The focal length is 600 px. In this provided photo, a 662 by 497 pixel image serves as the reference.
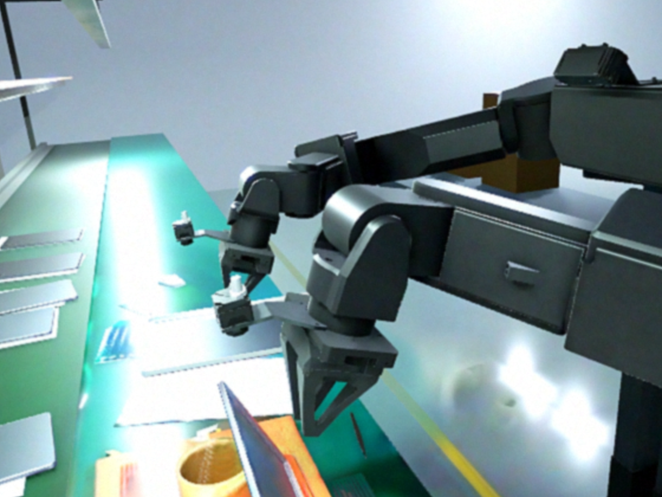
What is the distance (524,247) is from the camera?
0.418 m

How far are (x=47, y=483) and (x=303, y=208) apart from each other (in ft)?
1.813

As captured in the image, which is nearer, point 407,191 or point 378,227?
point 378,227

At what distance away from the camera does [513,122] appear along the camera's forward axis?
948 millimetres

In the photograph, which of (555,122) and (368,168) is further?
(368,168)

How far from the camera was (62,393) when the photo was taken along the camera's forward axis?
114.4 cm

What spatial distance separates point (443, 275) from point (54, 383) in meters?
0.984

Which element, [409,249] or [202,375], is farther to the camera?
[202,375]

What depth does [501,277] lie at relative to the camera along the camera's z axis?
43.1cm

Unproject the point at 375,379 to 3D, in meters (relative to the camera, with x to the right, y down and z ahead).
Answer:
(0.036, 0.105, 0.479)

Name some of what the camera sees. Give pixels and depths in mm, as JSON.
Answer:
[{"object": "grey panel", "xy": [27, 447], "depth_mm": 963}]

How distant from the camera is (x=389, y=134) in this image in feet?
3.462

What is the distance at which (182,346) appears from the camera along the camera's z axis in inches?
30.80

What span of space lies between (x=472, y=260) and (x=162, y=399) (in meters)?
0.772

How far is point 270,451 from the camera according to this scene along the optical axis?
79.5 centimetres

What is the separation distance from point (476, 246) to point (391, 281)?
6.8 centimetres

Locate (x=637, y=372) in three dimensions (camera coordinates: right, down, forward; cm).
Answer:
(19.8, 8.0, 37.8)

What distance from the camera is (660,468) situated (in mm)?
944
